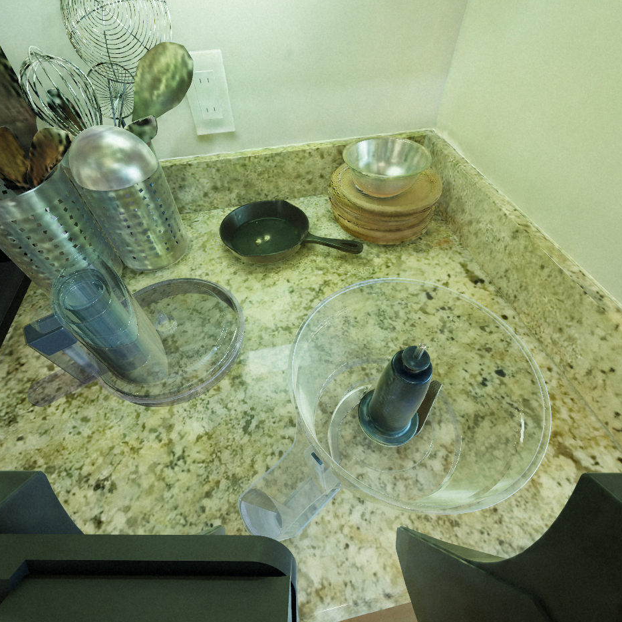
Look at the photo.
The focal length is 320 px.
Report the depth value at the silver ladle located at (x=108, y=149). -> 315 mm.
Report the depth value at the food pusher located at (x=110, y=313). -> 305 mm.
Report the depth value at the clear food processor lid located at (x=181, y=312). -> 433 mm.
